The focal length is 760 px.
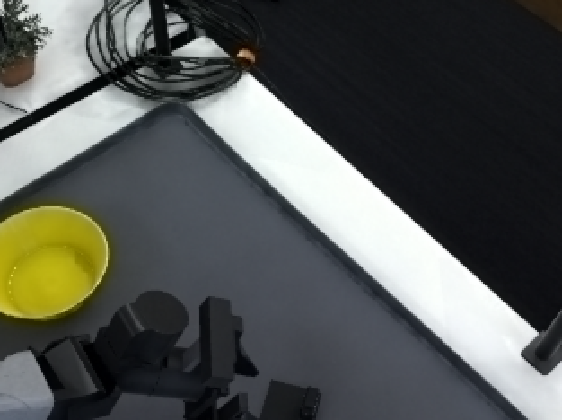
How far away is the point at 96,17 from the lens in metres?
1.36

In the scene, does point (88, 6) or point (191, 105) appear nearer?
point (191, 105)

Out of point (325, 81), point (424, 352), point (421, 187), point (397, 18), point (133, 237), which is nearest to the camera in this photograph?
point (424, 352)

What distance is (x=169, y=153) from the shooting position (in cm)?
124.7

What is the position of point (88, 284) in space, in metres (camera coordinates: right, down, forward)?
(-0.274, 0.107, 1.098)

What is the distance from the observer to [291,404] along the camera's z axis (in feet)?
3.30

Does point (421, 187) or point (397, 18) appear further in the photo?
point (397, 18)

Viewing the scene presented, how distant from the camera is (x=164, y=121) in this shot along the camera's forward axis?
128.6 cm

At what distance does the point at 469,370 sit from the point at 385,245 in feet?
0.77

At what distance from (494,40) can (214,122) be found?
1.54 meters

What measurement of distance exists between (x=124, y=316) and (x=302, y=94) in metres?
1.68

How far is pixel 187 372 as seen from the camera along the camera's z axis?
82.3 centimetres

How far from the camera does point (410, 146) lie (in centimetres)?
224.2

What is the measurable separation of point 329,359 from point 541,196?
1.32 metres

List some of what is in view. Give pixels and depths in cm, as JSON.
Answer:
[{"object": "yellow bowl", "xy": [61, 264], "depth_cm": 111.6}, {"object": "coiled black cable", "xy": [182, 96], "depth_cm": 129.8}]

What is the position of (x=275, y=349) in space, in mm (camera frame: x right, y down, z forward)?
(-7, 193, 1054)

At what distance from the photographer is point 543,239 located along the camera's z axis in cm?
206.5

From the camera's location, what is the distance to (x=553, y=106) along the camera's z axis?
7.720 feet
